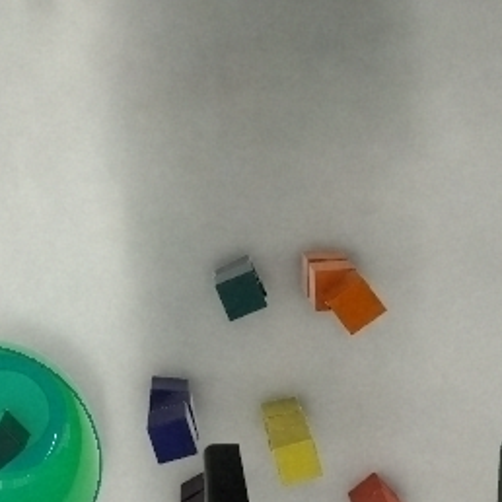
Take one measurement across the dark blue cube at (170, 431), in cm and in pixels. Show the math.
Physical size ≈ 3.2 cm
Edges: (164, 408), (179, 458)
Size in pixels = √((179 - 164)² + (458 - 408)²) = 52 px
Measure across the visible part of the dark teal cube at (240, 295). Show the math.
Physical size ≈ 3.0 cm
Edges: (230, 270), (248, 313)
Size in pixels = √((248 - 230)² + (313 - 270)²) = 47 px
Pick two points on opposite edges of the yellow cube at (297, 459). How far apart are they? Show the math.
Physical size ≈ 3.4 cm
Edges: (288, 428), (303, 480)
Size in pixels = √((303 - 288)² + (480 - 428)²) = 54 px
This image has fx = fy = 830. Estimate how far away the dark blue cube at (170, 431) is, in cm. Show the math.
Distance from the camera = focal length · physical size / size in pixels = 830 · 3.2 / 52 = 51.1 cm
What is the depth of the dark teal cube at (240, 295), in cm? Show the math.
Distance from the camera = focal length · physical size / size in pixels = 830 · 3.0 / 47 = 53.0 cm
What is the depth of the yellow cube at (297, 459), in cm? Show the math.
Distance from the camera = focal length · physical size / size in pixels = 830 · 3.4 / 54 = 52.3 cm
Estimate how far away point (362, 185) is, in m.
0.551
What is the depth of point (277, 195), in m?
0.554
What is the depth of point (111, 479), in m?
0.601
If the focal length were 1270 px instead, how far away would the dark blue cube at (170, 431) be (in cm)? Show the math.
Distance from the camera = focal length · physical size / size in pixels = 1270 · 3.2 / 52 = 78.2 cm
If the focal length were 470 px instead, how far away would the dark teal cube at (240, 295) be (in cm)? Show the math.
Distance from the camera = focal length · physical size / size in pixels = 470 · 3.0 / 47 = 30.0 cm
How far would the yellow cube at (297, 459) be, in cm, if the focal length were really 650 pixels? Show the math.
Distance from the camera = focal length · physical size / size in pixels = 650 · 3.4 / 54 = 40.9 cm
